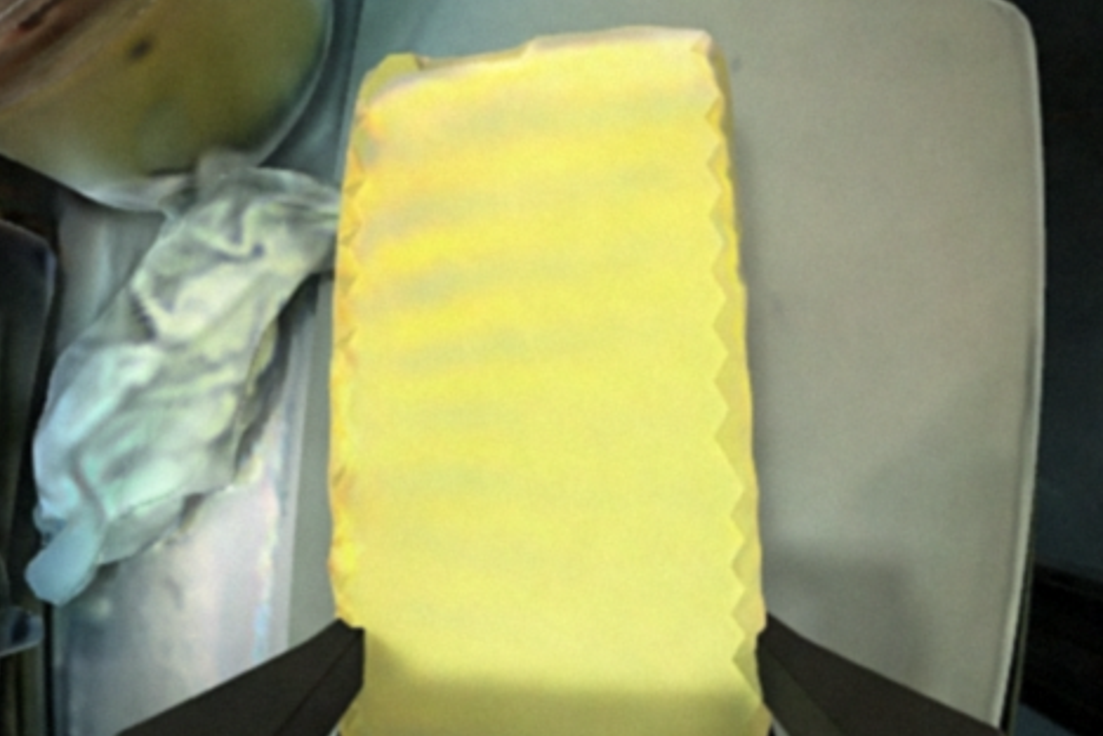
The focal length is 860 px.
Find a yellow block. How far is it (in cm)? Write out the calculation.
Location: (599, 555)
Edges: (327, 484), (751, 459)
Apparent size = √((751 − 327)² + (484 − 459)²) = 425 px
Real size ≈ 6.6 cm
Distance = focal length × real size ÷ apparent size = 860 × 6.6 ÷ 425 = 13.4 cm
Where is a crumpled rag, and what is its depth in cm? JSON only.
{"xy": [133, 475], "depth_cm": 20.3}
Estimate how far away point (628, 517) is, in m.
0.12
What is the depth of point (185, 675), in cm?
21.7
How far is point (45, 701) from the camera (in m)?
0.22
